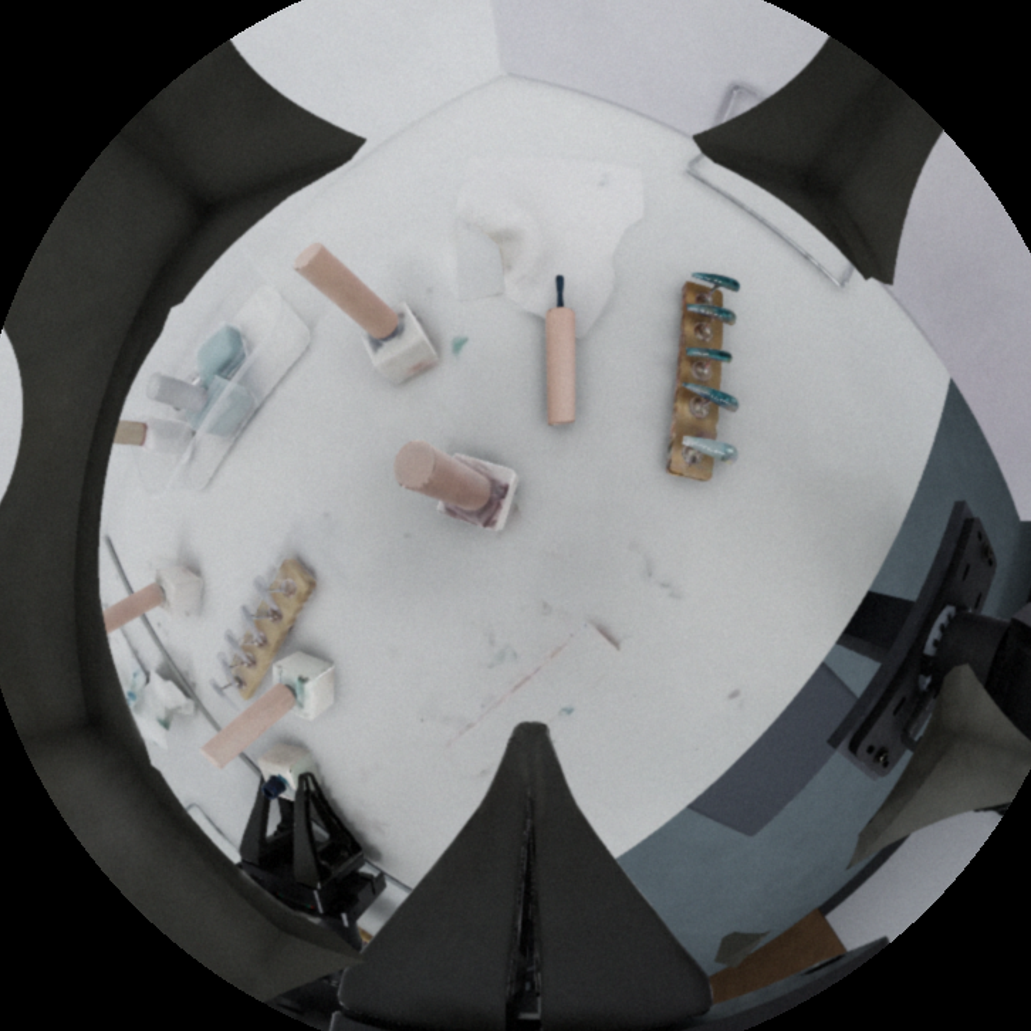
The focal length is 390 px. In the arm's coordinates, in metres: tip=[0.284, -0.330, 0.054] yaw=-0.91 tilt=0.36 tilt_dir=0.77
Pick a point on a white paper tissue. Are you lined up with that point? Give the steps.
White paper tissue: pixel (558, 230)
Going straight down, the gripper lands at: (541, 631)
Offset right in the image: about 0.012 m
Offset up in the image: about 0.231 m
Image right, in the arm's axes = (cos(yaw), sin(yaw)) = (cos(-0.91), sin(-0.91)) = (0.614, -0.790)
Image up, in the arm's axes = (-sin(yaw), cos(yaw)) = (0.790, 0.614)
Move = offset right * image right + offset up * image up = 0.012 * (0.614, -0.790) + 0.231 * (0.790, 0.614) = (0.190, 0.132) m
Target = tip + move = (0.284, -0.330) + (0.190, 0.132) = (0.474, -0.198) m
Length of the move = sqrt(0.190^2 + 0.132^2) = 0.231 m
Lined up (within 0.02 m)? 0.231 >= 0.02, so no
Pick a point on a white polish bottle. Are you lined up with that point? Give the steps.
White polish bottle: pixel (399, 361)
Going straight down, the gripper lands at: (541, 631)
Offset right in the image: about -0.069 m
Offset up in the image: about 0.135 m
Image right, in the arm's axes = (cos(yaw), sin(yaw)) = (cos(-0.91), sin(-0.91)) = (0.614, -0.790)
Image up, in the arm's axes = (-sin(yaw), cos(yaw)) = (0.790, 0.614)
Move = offset right * image right + offset up * image up = -0.069 * (0.614, -0.790) + 0.135 * (0.790, 0.614) = (0.064, 0.137) m
Target = tip + move = (0.284, -0.330) + (0.064, 0.137) = (0.348, -0.193) m
Length of the move = sqrt(0.064^2 + 0.137^2) = 0.151 m
Lined up (within 0.02 m)? 0.151 >= 0.02, so no
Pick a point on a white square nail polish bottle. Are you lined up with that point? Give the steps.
White square nail polish bottle: pixel (284, 759)
Going straight down, the gripper lands at: (541, 631)
Offset right in the image: about -0.163 m
Offset up in the image: about -0.099 m
Image right, in the arm's axes = (cos(yaw), sin(yaw)) = (cos(-0.91), sin(-0.91)) = (0.614, -0.790)
Image up, in the arm's axes = (-sin(yaw), cos(yaw)) = (0.790, 0.614)
Move = offset right * image right + offset up * image up = -0.163 * (0.614, -0.790) + (-0.099) * (0.790, 0.614) = (-0.178, 0.068) m
Target = tip + move = (0.284, -0.330) + (-0.178, 0.068) = (0.106, -0.262) m
Length of the move = sqrt((-0.178)^2 + 0.068^2) = 0.191 m
Lined up (within 0.02 m)? 0.191 >= 0.02, so no
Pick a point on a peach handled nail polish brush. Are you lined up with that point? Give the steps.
Peach handled nail polish brush: pixel (557, 358)
Going straight down, the gripper lands at: (541, 631)
Offset right in the image: about 0.009 m
Offset up in the image: about 0.134 m
Image right, in the arm's axes = (cos(yaw), sin(yaw)) = (cos(-0.91), sin(-0.91)) = (0.614, -0.790)
Image up, in the arm's axes = (-sin(yaw), cos(yaw)) = (0.790, 0.614)
Move = offset right * image right + offset up * image up = 0.009 * (0.614, -0.790) + 0.134 * (0.790, 0.614) = (0.111, 0.075) m
Target = tip + move = (0.284, -0.330) + (0.111, 0.075) = (0.395, -0.255) m
Length of the move = sqrt(0.111^2 + 0.075^2) = 0.134 m
Lined up (within 0.02 m)? 0.134 >= 0.02, so no
